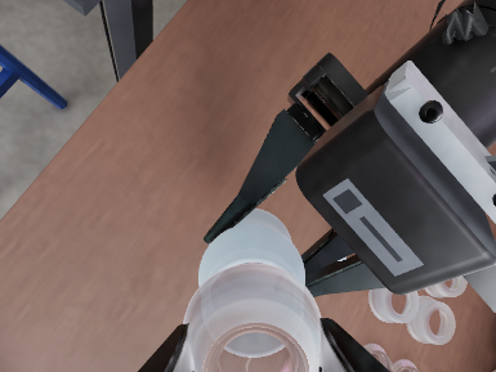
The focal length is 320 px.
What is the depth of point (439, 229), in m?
0.064
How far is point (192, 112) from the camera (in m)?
0.281
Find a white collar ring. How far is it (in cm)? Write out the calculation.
Location: (419, 330)
Edge pixels: (423, 343), (442, 302)
Apparent size = √((442 − 423)² + (343 − 302)²) = 45 px
True size ≈ 4.3 cm
Distance from the camera = focal length × true size / apparent size = 320 × 4.3 / 45 = 30.6 cm
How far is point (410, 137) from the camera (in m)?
0.073
